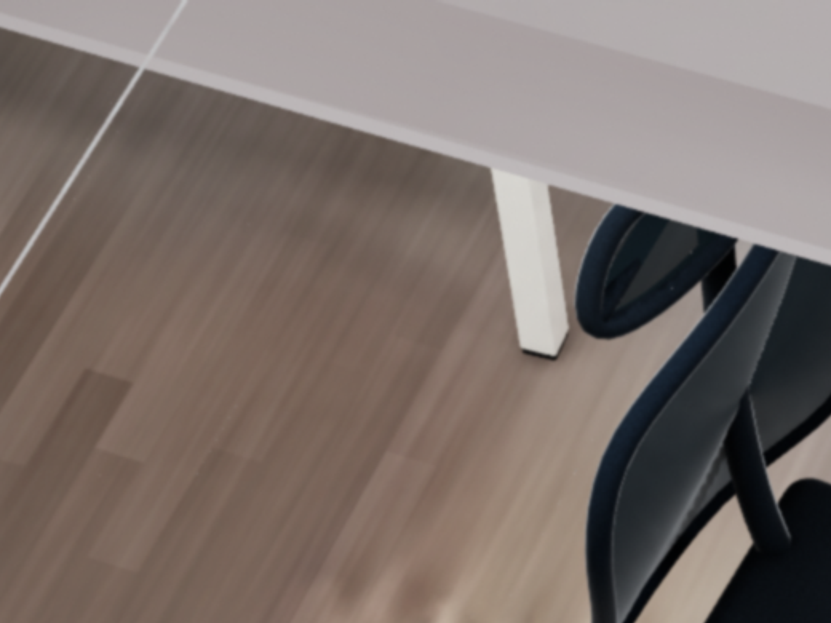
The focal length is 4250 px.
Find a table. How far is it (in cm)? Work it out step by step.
Location: (521, 205)
Opposite edges: (508, 266), (557, 258)
Size in the image = sqrt((557 - 508)**2 + (266 - 258)**2) = 50 px
True size ~ 6.4 cm
Depth = focal length * true size / size in the image = 4250 * 6.4 / 50 = 544.0 cm
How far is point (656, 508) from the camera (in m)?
4.290
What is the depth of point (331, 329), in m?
5.452
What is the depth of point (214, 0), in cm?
217.5
